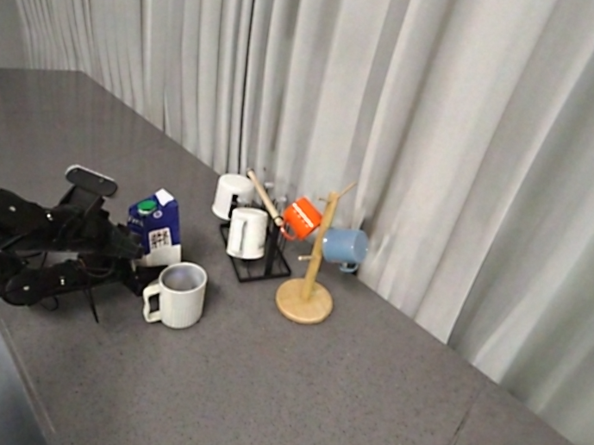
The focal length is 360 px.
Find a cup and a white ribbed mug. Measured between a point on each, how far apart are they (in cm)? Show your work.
Cup: at (174, 301), depth ≈ 65.3 cm
White ribbed mug: at (246, 237), depth ≈ 78.5 cm
Difference in the image plane ≈ 14.4 cm
Depth difference = 78.5 − 65.3 = 13.2 cm
Total distance = √(difference in the image plane² + depth difference²) = √(14.4² + 13.2²) = 19.5 cm
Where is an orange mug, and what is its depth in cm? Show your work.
Position in the image: (306, 215)
Edge pixels: (284, 234), (314, 206)
Size in the image = √((314 − 284)² + (234 − 206)²) = 41 px
Physical size ≈ 8.4 cm
Distance from the camera = focal length × physical size / size in the image = 360 × 8.4 / 41 = 73.8 cm
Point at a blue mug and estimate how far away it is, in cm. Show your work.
Position in the image: (342, 239)
Edge pixels: (322, 246), (367, 252)
Size in the image = √((367 − 322)² + (252 − 246)²) = 45 px
Physical size ≈ 9.1 cm
Distance from the camera = focal length × physical size / size in the image = 360 × 9.1 / 45 = 72.8 cm
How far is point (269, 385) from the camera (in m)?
0.641
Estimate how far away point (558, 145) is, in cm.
59.6
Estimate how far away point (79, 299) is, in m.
0.692
